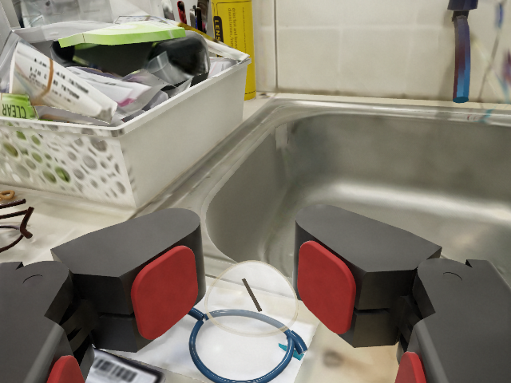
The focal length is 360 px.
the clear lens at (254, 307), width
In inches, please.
1.6
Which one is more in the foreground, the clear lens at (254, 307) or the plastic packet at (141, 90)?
clear lens
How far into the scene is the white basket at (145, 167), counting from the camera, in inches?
11.8
